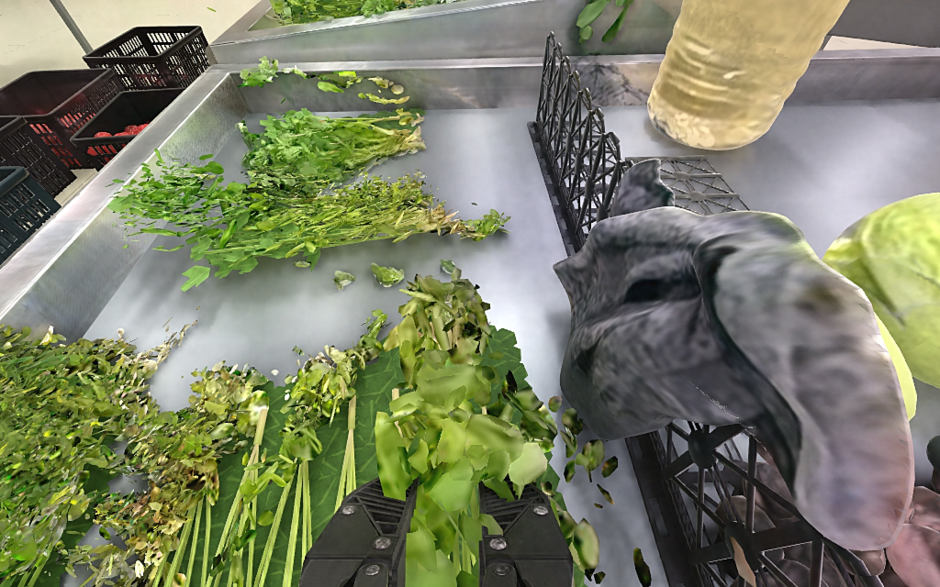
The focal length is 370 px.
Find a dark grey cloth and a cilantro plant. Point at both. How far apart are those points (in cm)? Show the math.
Dark grey cloth: at (711, 333), depth ≈ 14.5 cm
Cilantro plant: at (462, 371), depth ≈ 16.4 cm
Offset across the image ≈ 9.9 cm
Depth offset = 16.4 - 14.5 = 1.9 cm
Distance = √(offset across the image² + depth offset²) = √(9.9² + 1.9²) = 10.1 cm
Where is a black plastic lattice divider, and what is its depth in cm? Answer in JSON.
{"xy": [558, 189], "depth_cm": 45.6}
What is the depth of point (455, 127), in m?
0.564
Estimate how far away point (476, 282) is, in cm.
36.1
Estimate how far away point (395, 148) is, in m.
0.492
